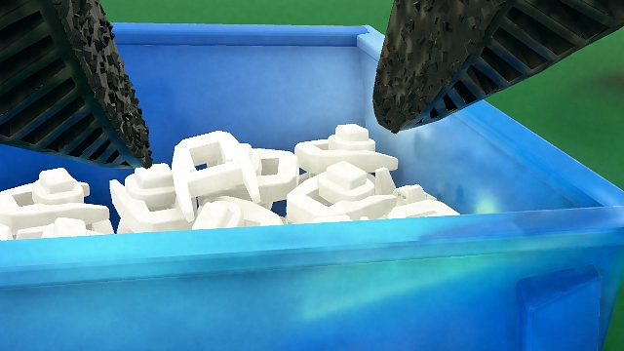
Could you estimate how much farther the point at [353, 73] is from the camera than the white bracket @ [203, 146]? 4.7 cm
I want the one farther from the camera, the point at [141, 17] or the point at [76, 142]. The point at [141, 17]
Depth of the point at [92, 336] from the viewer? 14.7 cm
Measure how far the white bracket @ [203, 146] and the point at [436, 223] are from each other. 9.4 cm
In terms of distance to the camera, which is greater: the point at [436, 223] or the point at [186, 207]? The point at [186, 207]
